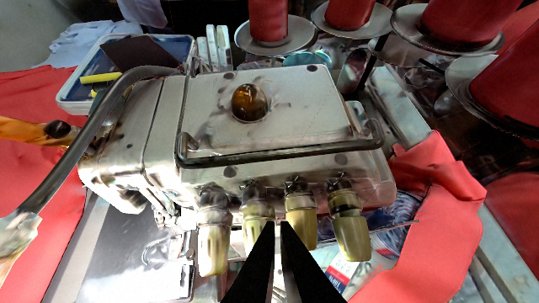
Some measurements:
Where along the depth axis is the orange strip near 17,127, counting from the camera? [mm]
91 millimetres
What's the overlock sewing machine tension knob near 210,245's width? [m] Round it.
0.02 metres
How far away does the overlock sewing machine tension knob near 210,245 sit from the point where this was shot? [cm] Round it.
10 centimetres
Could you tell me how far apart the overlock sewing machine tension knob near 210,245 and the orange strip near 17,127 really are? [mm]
115 millimetres
